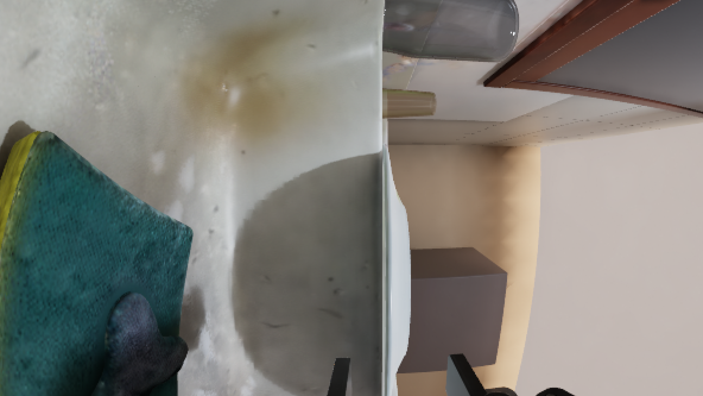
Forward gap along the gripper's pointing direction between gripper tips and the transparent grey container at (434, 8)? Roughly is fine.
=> Counting only the direction the gripper points, the transparent grey container at (434, 8) is ahead of the jaw tips by 8 centimetres.
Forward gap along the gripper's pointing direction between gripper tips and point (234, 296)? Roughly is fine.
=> Counting only the direction the gripper points, point (234, 296) is ahead of the jaw tips by 5 centimetres.
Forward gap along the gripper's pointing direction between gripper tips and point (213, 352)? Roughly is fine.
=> Counting only the direction the gripper points, point (213, 352) is ahead of the jaw tips by 2 centimetres.
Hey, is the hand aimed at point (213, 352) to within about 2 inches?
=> no
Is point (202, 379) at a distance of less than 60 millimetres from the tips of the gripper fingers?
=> no
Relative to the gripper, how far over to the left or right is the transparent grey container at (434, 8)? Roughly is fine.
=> In the left-right direction, the transparent grey container at (434, 8) is displaced from the claw by 4 centimetres to the right.
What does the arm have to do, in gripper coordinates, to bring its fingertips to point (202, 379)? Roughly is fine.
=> The fingertips will meet point (202, 379) after a gripper-frame move of 11 centimetres to the left, 2 centimetres down and 1 centimetre forward.
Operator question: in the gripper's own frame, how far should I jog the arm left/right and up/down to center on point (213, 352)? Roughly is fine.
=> To center point (213, 352) on the tool axis, the gripper moves 11 centimetres to the left and 1 centimetre down.
